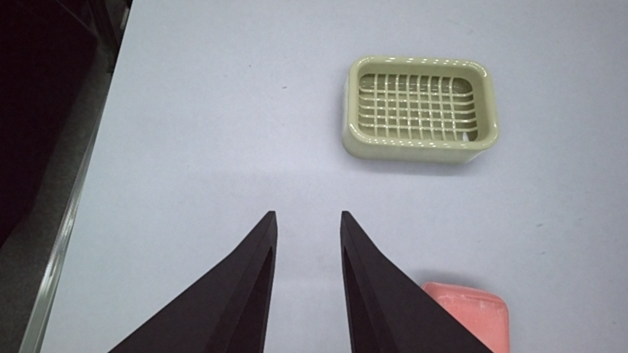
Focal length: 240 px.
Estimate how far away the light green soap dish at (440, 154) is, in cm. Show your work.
Actual size ≈ 12.5 cm
Opposite edges: (342, 105), (497, 114)
Size in the image = √((497 - 342)² + (114 - 105)²) = 155 px
Distance from the camera = focal length · actual size / size in the image = 240 · 12.5 / 155 = 19.4 cm
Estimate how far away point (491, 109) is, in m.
0.196
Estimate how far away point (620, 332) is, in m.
0.183
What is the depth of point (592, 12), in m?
0.264
